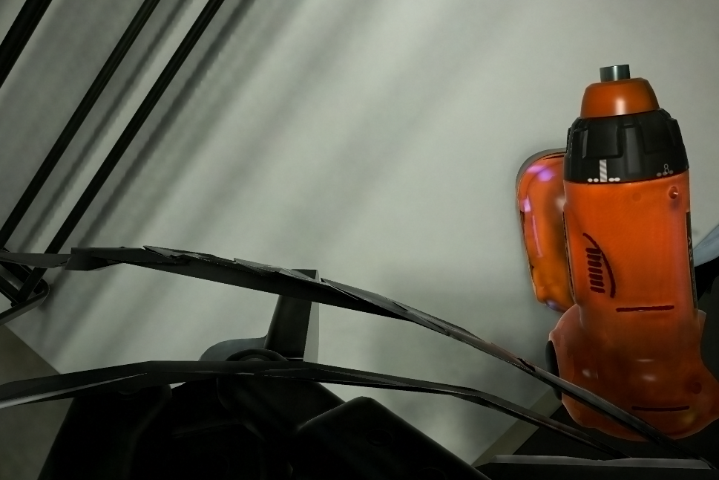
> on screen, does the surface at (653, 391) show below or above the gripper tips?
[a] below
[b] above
a
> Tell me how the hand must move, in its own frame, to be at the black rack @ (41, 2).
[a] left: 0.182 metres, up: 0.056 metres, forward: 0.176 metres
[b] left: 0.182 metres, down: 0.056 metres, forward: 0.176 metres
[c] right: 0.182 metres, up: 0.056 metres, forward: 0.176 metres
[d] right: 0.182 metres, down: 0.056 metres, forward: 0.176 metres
a
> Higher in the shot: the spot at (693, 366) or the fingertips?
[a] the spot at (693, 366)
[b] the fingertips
b
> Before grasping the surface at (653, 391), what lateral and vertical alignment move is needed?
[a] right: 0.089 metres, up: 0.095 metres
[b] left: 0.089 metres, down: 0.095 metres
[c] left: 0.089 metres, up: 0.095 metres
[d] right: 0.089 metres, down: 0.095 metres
d
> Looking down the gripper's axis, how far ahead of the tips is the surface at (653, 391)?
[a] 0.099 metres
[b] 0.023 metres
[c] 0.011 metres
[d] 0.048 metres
a
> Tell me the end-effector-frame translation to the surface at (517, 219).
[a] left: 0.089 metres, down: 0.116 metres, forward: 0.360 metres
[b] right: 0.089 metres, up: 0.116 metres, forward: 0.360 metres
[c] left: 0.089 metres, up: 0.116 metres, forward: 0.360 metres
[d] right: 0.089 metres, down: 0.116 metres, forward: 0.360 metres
d
